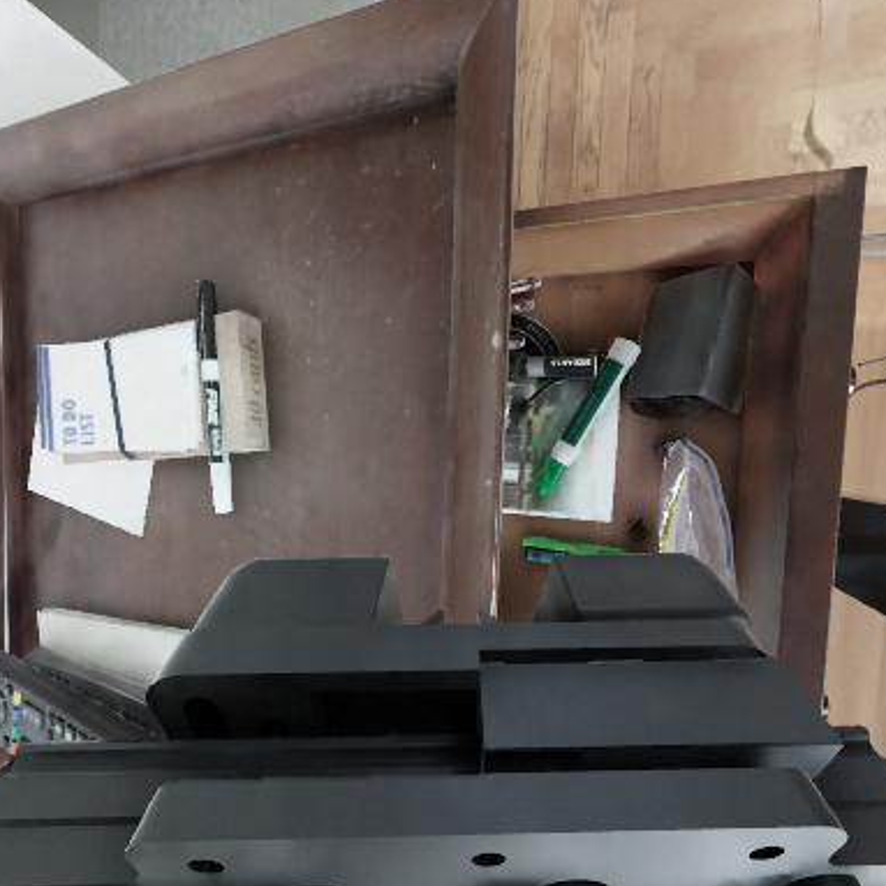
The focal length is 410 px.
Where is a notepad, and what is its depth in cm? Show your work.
Location: (163, 415)
Edge pixels: (115, 335), (125, 462)
Size in pixels = sqrt((125 - 115)^2 + (462 - 335)^2) = 127 px
Actual size: about 8.0 cm
Distance from the camera = focal length * actual size / size in pixels = 410 * 8.0 / 127 = 25.8 cm
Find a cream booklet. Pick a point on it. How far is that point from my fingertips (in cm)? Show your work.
Where the fingertips would meet: pixel (460, 623), depth: about 15.7 cm
Cream booklet: pixel (68, 635), depth: about 30.3 cm
Ahead = object depth - fingertip depth = 30.3 - 15.7 = 14.6 cm
Right of the fingertips: about -29.1 cm
Down from the fingertips: about 6.7 cm
Distance = sqrt(ahead^2 + right^2 + down^2) = sqrt(14.6^2 + (-29.1)^2 + 6.7^2) = 33.2 cm
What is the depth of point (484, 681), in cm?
3.7
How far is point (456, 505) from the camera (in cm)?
19.4
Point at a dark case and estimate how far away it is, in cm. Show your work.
Location: (702, 313)
Edge pixels: (682, 418), (704, 270)
Size in pixels = sqrt((704 - 682)^2 + (418 - 270)^2) = 150 px
Actual size: about 9.0 cm
Distance from the camera = focal length * actual size / size in pixels = 410 * 9.0 / 150 = 24.6 cm
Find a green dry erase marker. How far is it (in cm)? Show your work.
Location: (579, 424)
Edge pixels: (559, 460), (631, 340)
Size in pixels = sqrt((631 - 559)^2 + (460 - 340)^2) = 140 px
Actual size: about 9.2 cm
Distance from the camera = focal length * actual size / size in pixels = 410 * 9.2 / 140 = 26.9 cm
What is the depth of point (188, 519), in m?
0.274
